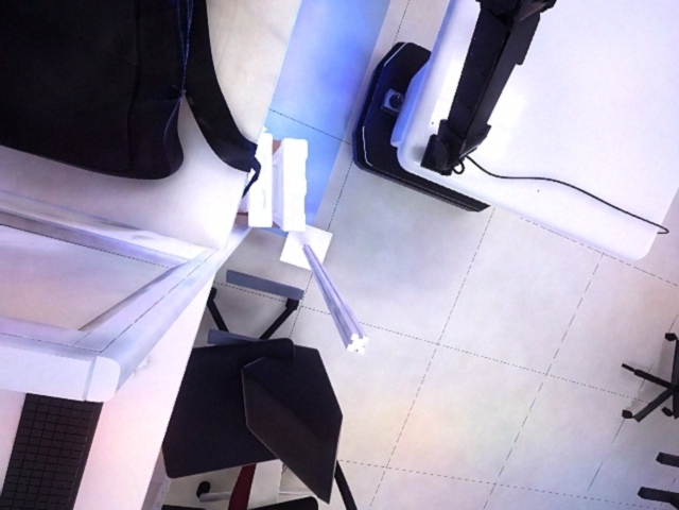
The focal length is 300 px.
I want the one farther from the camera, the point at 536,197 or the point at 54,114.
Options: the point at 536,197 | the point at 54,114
the point at 536,197
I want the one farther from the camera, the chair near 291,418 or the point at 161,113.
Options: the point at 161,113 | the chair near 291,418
the chair near 291,418
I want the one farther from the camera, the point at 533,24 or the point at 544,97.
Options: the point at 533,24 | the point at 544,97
the point at 544,97
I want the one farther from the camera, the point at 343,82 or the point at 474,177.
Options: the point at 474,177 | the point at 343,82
the point at 343,82
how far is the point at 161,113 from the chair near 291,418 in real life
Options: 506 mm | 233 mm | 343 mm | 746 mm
746 mm
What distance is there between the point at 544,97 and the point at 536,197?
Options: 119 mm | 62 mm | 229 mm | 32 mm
229 mm
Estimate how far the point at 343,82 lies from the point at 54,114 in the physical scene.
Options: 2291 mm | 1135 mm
1135 mm
